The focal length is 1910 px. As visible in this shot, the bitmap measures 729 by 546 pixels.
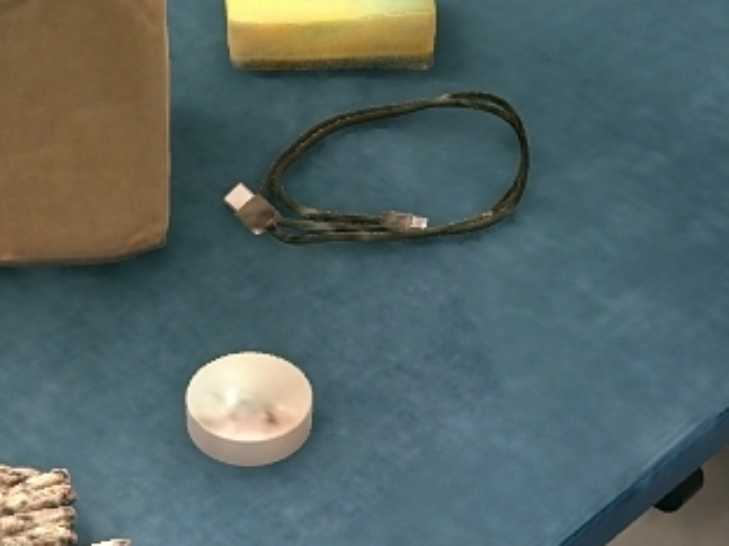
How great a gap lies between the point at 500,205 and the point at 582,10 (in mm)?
196

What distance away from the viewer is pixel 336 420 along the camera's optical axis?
0.83 m

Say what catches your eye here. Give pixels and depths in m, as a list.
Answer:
- black cable (268, 216): 0.923 m
- sponge block (341, 24): 1.008 m

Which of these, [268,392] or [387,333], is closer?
[268,392]

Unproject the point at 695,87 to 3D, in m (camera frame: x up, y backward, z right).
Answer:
(0.100, -1.029, 0.179)

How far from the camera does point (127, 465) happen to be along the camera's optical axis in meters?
0.81

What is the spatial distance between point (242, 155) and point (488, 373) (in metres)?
0.19

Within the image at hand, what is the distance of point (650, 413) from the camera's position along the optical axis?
33.07 inches

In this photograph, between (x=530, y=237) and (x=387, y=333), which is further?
(x=530, y=237)

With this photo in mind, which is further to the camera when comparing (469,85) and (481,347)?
(469,85)

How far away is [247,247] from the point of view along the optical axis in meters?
0.92

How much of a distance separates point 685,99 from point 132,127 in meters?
0.32

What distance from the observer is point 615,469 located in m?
0.81

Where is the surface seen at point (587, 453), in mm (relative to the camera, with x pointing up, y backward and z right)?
(-77, -820, 95)

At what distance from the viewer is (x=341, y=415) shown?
0.83m

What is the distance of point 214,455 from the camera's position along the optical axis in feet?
2.65

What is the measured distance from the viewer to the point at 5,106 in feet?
2.74

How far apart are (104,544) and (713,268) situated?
336 mm
